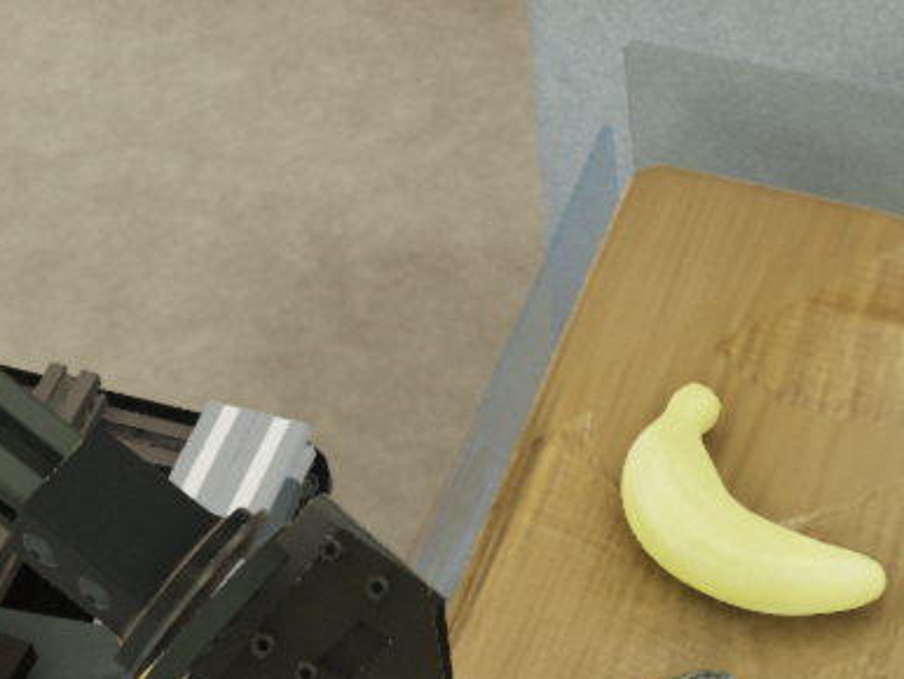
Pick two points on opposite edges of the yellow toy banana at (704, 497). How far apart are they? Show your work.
Actual size ≈ 8.7 cm
Edges: (642, 433), (816, 613)
Apparent size = √((816 − 642)² + (613 − 433)²) = 250 px
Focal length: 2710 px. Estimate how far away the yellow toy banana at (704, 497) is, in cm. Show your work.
Depth = focal length × actual size ÷ apparent size = 2710 × 8.7 ÷ 250 = 94.3 cm
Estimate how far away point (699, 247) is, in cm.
99.3
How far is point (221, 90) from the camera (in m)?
1.956
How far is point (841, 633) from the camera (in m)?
0.898
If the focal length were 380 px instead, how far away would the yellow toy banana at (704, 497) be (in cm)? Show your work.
Depth = focal length × actual size ÷ apparent size = 380 × 8.7 ÷ 250 = 13.2 cm
